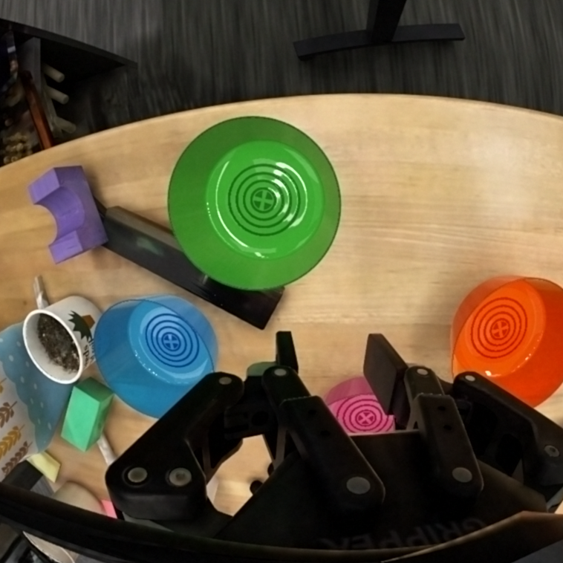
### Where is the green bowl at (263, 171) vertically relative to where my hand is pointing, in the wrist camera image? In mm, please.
86mm up

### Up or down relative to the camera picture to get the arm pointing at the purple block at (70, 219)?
Up

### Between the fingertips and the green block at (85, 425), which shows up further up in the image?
The fingertips

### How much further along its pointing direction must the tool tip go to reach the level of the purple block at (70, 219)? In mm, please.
About 138mm

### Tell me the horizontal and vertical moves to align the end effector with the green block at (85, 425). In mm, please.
224mm to the left, 169mm down

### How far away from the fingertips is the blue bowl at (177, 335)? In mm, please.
About 201mm

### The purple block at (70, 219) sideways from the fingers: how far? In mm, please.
197mm to the left

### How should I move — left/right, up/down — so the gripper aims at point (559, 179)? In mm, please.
214mm to the right, 109mm up

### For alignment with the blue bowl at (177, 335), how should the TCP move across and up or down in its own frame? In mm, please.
109mm to the left, 62mm down

